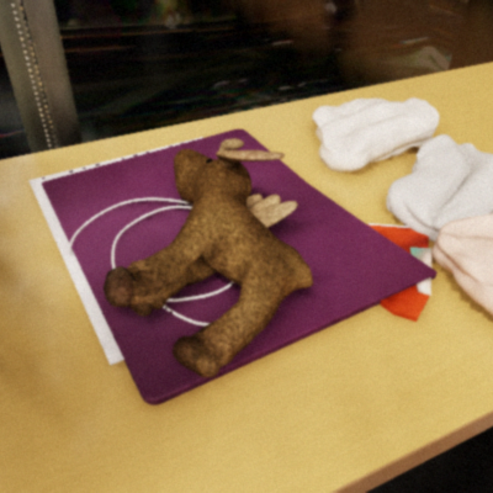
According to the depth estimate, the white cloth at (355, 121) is 55.9 centimetres from the camera.
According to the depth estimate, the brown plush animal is 37.8 centimetres from the camera.
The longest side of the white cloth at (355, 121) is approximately 13.9 centimetres.
